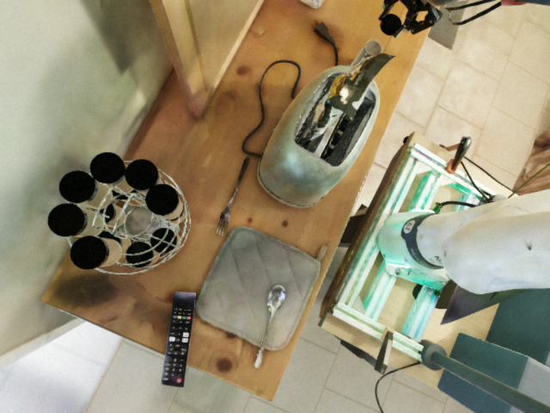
(1) Say whether the grey quilted mat at (277,261) is located less than 200 cm from the camera that shot this.
Solution: yes
(2) Say the depth of the spice rack at (141,216).
Solution: ~68.1 cm
(3) How far is the spot at pixel (467,95) from where the picture was taken?
Solution: ~189.9 cm
